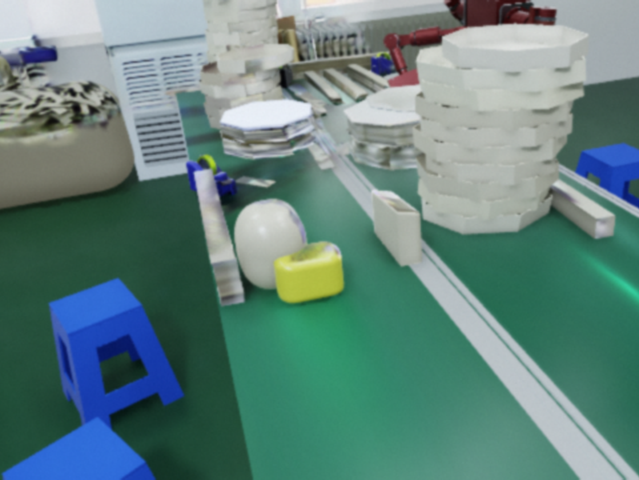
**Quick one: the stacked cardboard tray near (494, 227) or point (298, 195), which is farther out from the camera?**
point (298, 195)

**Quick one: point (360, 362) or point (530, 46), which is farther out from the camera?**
point (530, 46)

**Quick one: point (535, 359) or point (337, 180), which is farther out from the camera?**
point (337, 180)

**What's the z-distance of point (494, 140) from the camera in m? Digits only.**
1.59

